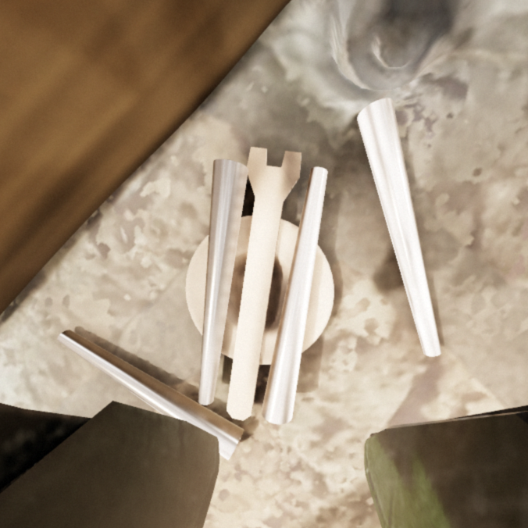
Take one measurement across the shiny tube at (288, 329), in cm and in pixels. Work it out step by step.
True span ≈ 15.7 cm
Opposite edges: (275, 424), (313, 167)
Span in pixels = sqrt((313 - 275)^2 + (424 - 167)^2) = 260 px
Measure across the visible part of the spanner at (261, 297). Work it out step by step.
True span ≈ 16.7 cm
Opposite edges: (251, 415), (273, 166)
Span in pixels = sqrt((273 - 251)^2 + (415 - 166)^2) = 250 px
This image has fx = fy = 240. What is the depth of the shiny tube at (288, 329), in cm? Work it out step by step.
Depth = focal length * true span / span in pixels = 240 * 15.7 / 260 = 14.5 cm
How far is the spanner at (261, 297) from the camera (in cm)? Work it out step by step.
Depth = focal length * true span / span in pixels = 240 * 16.7 / 250 = 16.0 cm
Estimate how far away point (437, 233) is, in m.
0.155
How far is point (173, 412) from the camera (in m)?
0.170
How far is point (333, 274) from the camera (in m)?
0.165
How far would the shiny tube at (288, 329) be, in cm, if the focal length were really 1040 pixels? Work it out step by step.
Depth = focal length * true span / span in pixels = 1040 * 15.7 / 260 = 62.8 cm
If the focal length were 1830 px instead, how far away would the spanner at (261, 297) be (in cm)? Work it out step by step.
Depth = focal length * true span / span in pixels = 1830 * 16.7 / 250 = 122.2 cm
